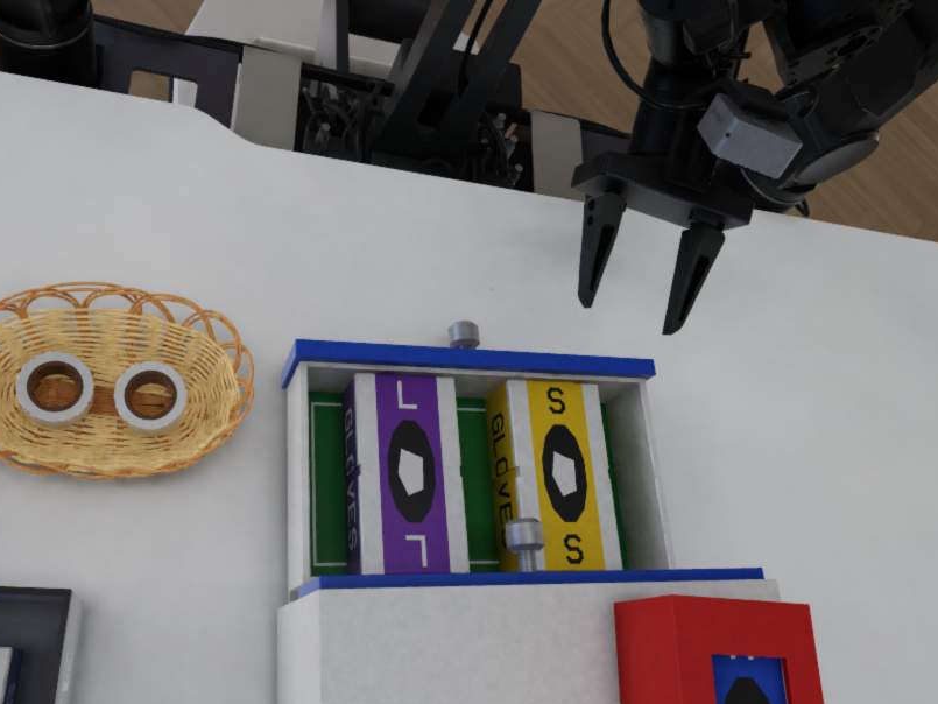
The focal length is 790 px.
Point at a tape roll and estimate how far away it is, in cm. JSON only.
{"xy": [40, 364], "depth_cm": 48.1}
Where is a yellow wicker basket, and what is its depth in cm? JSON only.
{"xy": [61, 453], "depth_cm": 48.3}
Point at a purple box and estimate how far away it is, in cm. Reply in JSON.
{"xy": [406, 420], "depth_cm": 51.0}
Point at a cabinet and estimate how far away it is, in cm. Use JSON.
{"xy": [455, 653], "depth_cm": 38.4}
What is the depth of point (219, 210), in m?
0.598
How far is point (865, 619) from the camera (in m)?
0.619
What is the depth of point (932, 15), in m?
0.560
